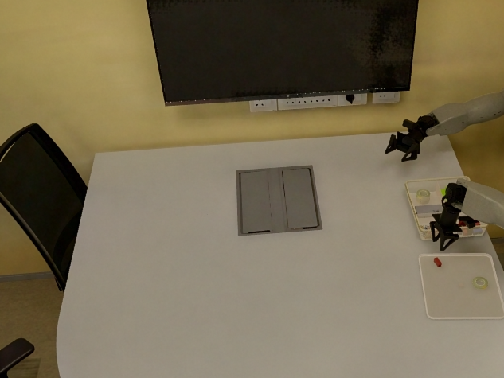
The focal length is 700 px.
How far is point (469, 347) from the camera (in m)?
2.178
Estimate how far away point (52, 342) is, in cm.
314.7
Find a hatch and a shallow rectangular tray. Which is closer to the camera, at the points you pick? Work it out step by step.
Hatch: at (296, 208), depth: about 267.7 cm
Shallow rectangular tray: at (455, 271), depth: about 241.1 cm
Compare the depths: 241.1 < 267.7
Closer: shallow rectangular tray
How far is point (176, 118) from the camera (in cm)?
289.7
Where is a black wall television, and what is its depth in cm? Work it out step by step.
Pixel: (357, 25)
Edges: (152, 32), (417, 17)
Apparent size = sqrt((417 - 152)^2 + (32 - 17)^2) = 265 px
True size: about 96.6 cm
Distance = focal length * true size / apparent size = 700 * 96.6 / 265 = 255.2 cm
